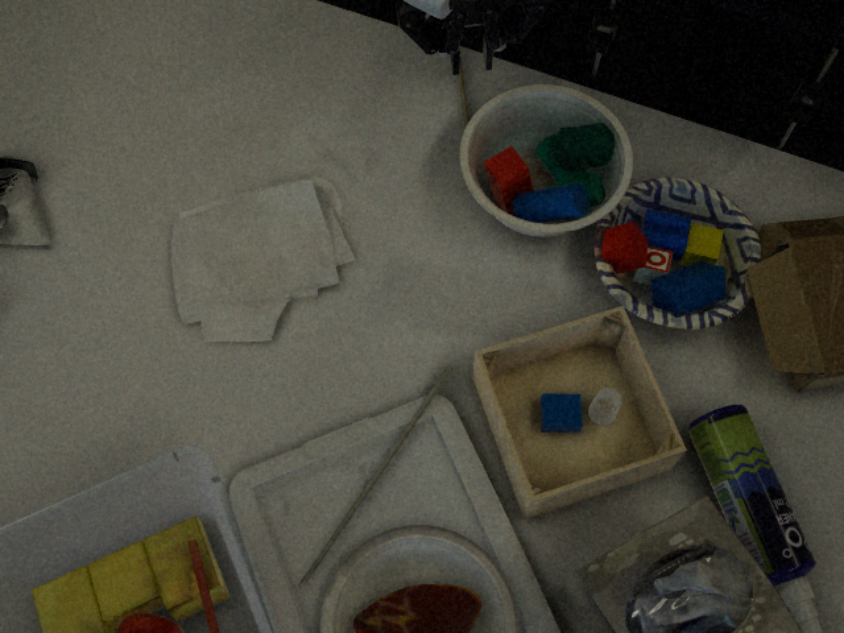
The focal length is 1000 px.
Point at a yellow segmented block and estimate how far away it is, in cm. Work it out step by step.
Location: (137, 584)
Edge pixels: (96, 595), (153, 576)
Size in pixels = √((153 - 96)² + (595 - 576)²) = 60 px
True size ≈ 4.5 cm
Distance = focal length × true size / size in pixels = 1000 × 4.5 / 60 = 75.0 cm
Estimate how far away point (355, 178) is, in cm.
95.8
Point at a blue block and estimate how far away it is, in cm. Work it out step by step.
Location: (686, 292)
Edge pixels: (653, 302), (725, 275)
Size in pixels = √((725 - 653)² + (302 - 275)²) = 77 px
True size ≈ 6.7 cm
Distance = focal length × true size / size in pixels = 1000 × 6.7 / 77 = 87.0 cm
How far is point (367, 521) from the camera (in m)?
0.819
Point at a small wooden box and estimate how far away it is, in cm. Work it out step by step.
Location: (584, 356)
Edge pixels: (550, 328), (606, 493)
Size in pixels = √((606 - 550)² + (493 - 328)²) = 174 px
True size ≈ 14.1 cm
Distance = focal length × true size / size in pixels = 1000 × 14.1 / 174 = 81.0 cm
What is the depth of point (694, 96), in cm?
112.1
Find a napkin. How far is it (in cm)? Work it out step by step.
Location: (274, 261)
Edge pixels: (174, 288), (346, 242)
Size in pixels = √((346 - 174)² + (288 - 242)²) = 178 px
True size ≈ 16.1 cm
Distance = focal length × true size / size in pixels = 1000 × 16.1 / 178 = 90.4 cm
